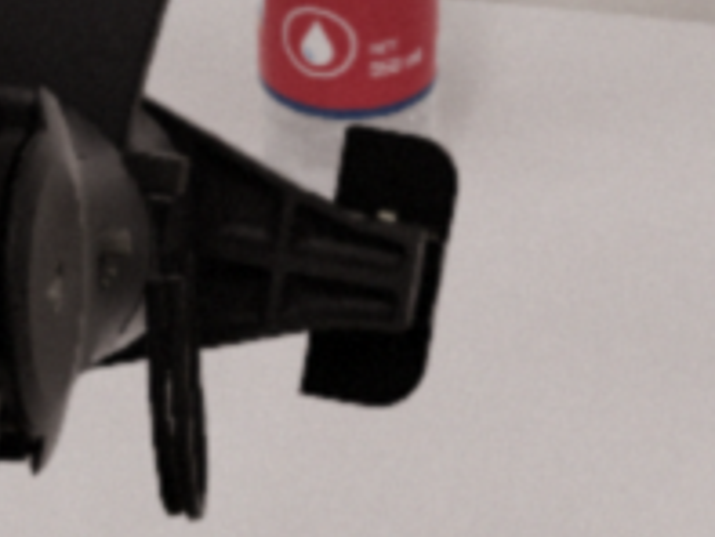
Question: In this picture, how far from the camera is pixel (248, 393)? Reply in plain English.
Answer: The depth is 990 mm.

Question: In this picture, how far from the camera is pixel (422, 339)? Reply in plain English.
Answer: The depth is 629 mm.

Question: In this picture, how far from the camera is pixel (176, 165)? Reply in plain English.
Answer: The depth is 564 mm.

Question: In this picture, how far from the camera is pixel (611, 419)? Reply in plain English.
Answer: The depth is 979 mm.

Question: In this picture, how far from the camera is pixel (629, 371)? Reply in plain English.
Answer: The depth is 1000 mm.

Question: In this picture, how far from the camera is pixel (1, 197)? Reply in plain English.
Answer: The depth is 457 mm.

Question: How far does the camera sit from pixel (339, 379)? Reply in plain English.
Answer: Estimated at 632 mm.

